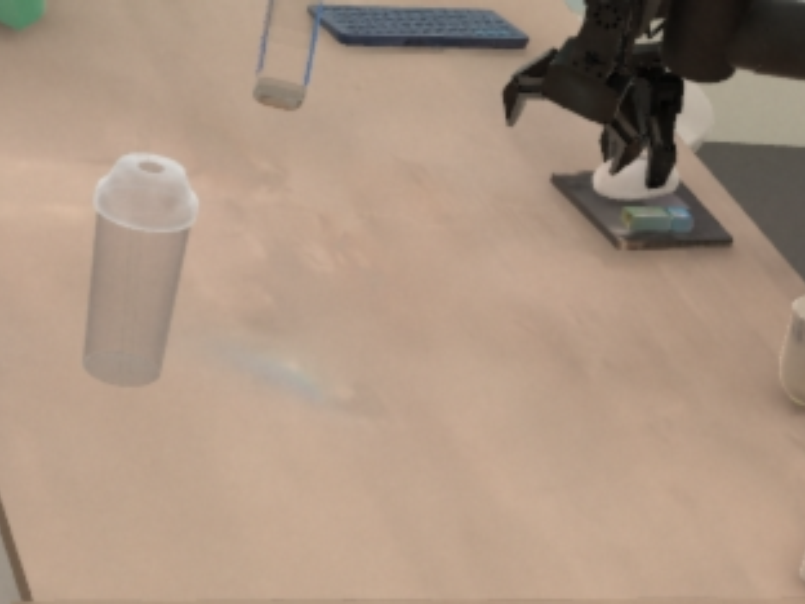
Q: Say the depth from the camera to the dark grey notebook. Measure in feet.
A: around 10.4 feet
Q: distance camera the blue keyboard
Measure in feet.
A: around 11.5 feet
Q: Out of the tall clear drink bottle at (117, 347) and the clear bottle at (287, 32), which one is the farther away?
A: the clear bottle
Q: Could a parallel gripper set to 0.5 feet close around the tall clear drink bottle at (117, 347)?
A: yes
